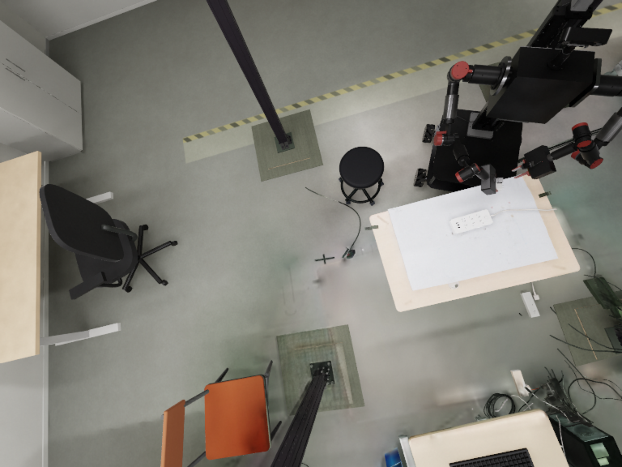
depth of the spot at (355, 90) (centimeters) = 261
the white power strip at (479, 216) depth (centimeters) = 157
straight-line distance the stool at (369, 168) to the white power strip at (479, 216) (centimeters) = 77
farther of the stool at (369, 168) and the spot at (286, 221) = spot at (286, 221)
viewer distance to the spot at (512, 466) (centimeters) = 125
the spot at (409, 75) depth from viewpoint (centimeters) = 255
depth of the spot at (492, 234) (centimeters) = 156
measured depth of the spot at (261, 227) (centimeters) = 248
